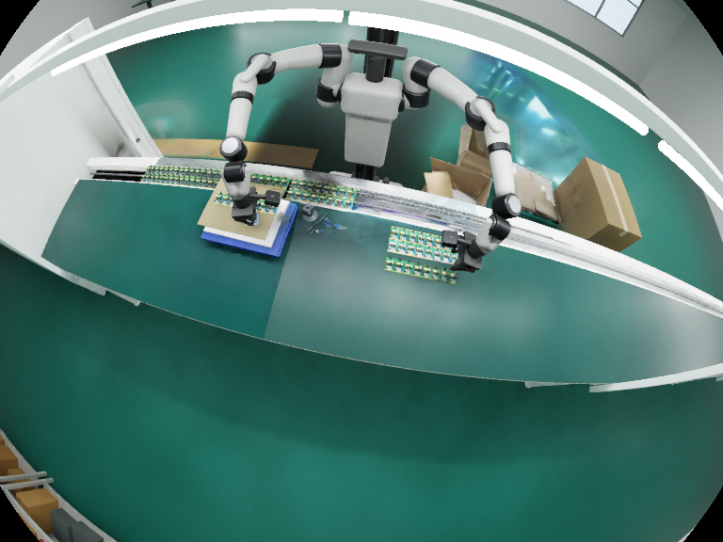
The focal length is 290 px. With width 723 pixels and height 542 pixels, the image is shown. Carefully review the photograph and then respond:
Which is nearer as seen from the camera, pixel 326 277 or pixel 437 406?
pixel 326 277

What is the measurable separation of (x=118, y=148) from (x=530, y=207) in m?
2.856

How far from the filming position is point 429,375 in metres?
1.459

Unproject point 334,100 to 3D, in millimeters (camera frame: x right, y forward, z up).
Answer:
(-94, 891, 597)

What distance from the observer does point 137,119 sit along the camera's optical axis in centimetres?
131.7

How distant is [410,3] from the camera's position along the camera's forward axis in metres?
0.284

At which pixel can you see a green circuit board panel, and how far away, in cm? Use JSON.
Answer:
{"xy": [428, 244], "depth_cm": 95.4}

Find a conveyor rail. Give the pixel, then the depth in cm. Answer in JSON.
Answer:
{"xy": [295, 174], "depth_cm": 104.6}

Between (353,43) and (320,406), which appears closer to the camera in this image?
(353,43)

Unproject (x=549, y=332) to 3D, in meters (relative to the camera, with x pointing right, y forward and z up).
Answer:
(0.673, 0.874, -0.221)

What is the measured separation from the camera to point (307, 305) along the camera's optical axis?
857mm

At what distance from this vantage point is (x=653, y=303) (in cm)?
95.8

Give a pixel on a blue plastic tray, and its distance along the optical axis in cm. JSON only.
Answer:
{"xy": [284, 227], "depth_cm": 90.8}

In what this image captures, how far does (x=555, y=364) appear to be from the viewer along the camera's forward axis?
2.728ft

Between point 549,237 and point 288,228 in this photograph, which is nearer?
point 288,228

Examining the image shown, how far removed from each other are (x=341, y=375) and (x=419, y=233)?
86.7cm

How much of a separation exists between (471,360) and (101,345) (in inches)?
84.16

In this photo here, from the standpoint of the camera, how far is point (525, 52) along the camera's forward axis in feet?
1.002

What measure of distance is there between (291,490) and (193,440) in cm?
59.9

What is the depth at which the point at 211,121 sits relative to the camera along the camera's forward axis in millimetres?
2065
